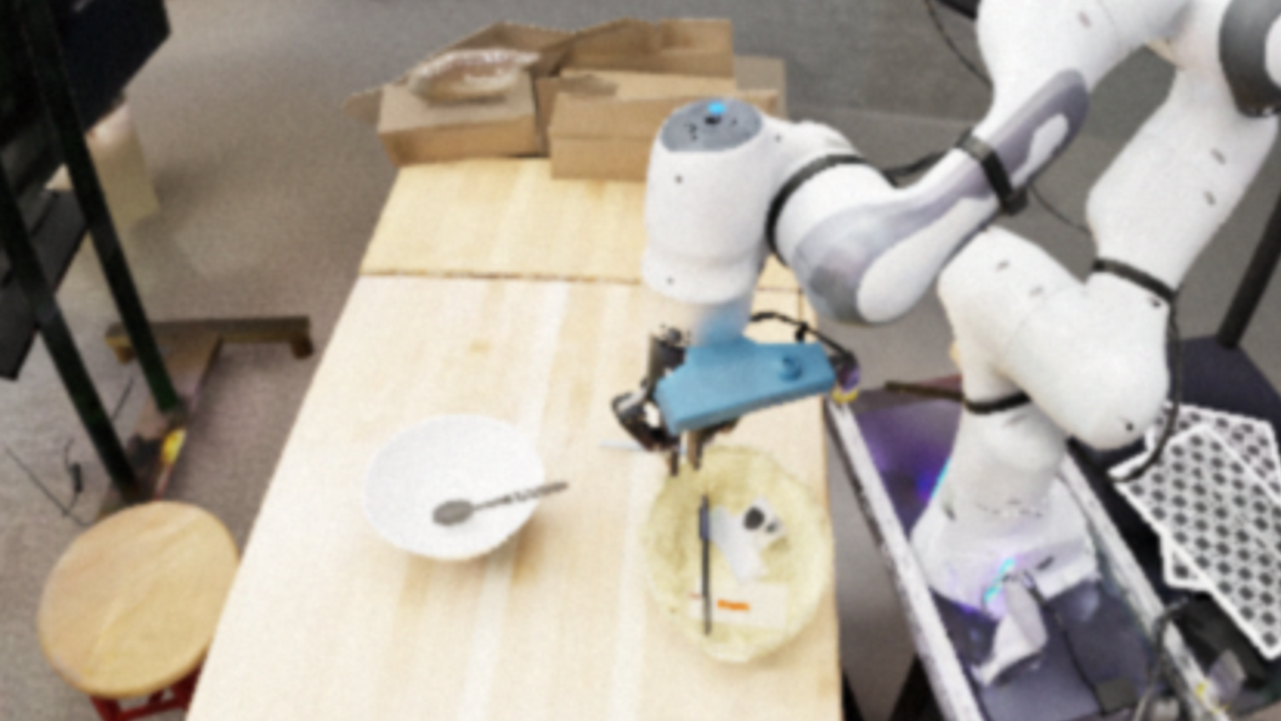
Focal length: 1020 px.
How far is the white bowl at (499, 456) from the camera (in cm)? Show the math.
True size ≈ 16.7 cm
Edge pixels: (362, 487), (535, 487)
Size in pixels = 535 - 362 = 173 px
Depth = focal length · true size / size in pixels = 1020 · 16.7 / 173 = 98.5 cm
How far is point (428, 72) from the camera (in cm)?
138.4
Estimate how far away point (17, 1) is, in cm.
142.3
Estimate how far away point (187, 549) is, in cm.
131.6
